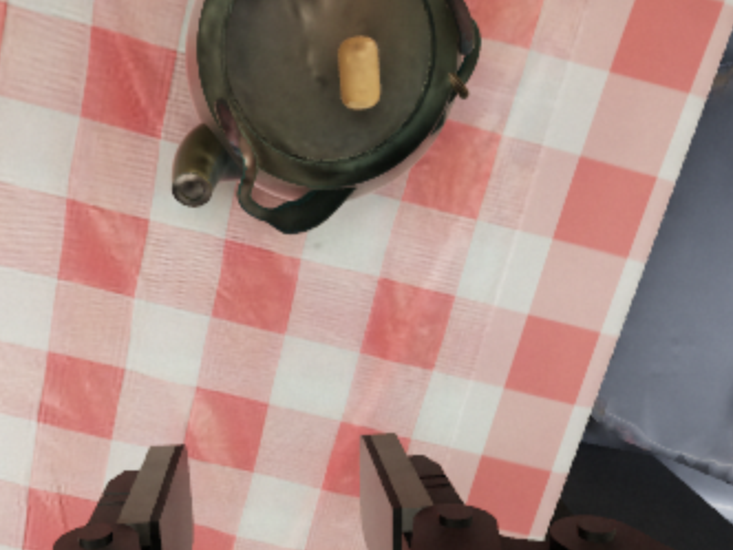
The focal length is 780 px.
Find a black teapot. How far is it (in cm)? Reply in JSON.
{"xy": [255, 162], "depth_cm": 23.1}
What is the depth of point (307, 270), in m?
0.30
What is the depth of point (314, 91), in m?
0.22
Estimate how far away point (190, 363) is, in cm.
31.2
